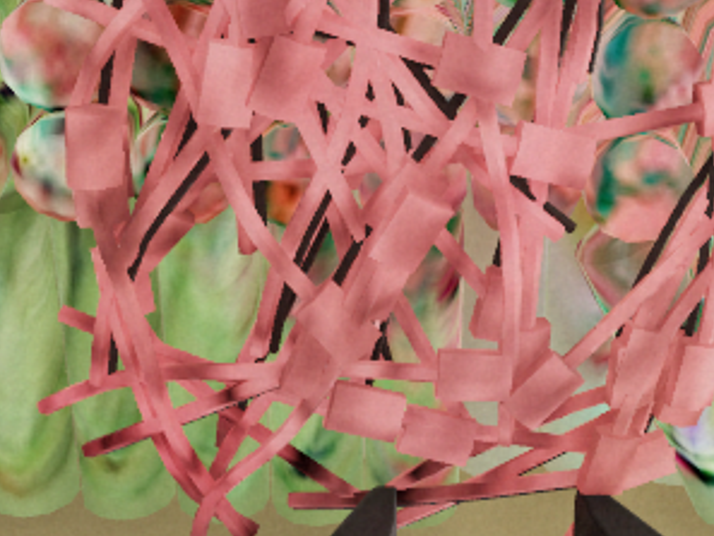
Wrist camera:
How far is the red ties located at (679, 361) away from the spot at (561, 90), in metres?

0.037 metres

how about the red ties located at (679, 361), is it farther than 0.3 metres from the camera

No

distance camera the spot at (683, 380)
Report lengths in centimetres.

16.8 centimetres

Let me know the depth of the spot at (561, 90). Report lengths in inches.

6.1 inches

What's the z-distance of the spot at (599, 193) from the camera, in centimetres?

18.0 centimetres

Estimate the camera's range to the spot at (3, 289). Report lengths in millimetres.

198 millimetres

